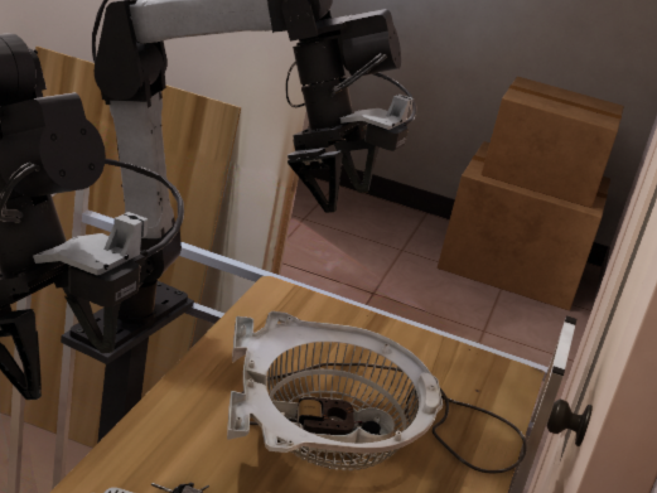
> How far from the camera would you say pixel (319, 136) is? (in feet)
4.0 feet
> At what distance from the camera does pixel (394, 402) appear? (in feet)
4.4 feet
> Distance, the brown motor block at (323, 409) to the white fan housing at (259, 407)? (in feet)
0.4 feet
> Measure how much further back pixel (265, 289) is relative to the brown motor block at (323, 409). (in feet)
1.1 feet
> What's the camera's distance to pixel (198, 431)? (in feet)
4.2 feet
